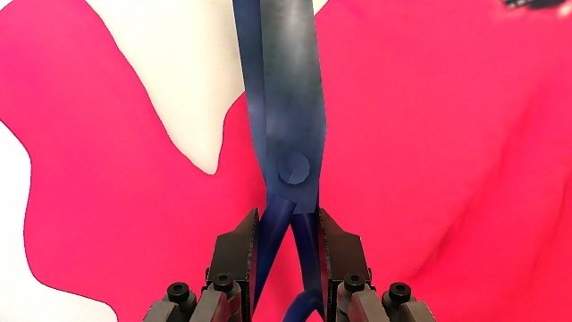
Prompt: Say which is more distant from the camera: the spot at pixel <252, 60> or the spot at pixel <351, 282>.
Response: spot at pixel <252, 60>

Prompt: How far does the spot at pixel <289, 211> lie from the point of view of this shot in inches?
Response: 8.3

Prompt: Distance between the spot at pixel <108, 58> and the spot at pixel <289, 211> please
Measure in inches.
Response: 6.2

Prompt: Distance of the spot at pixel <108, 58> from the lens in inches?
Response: 11.8

